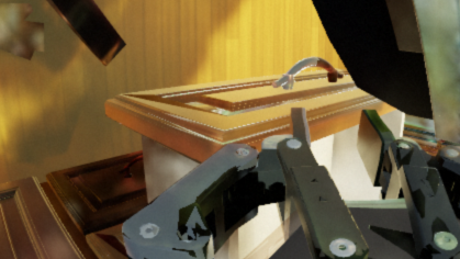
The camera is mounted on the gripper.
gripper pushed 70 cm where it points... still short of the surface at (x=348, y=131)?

no

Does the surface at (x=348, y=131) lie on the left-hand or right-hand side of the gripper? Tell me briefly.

Pretty sure it's right.

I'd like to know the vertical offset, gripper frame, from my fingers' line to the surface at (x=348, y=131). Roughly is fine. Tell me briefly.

The surface at (x=348, y=131) is 14 cm down.

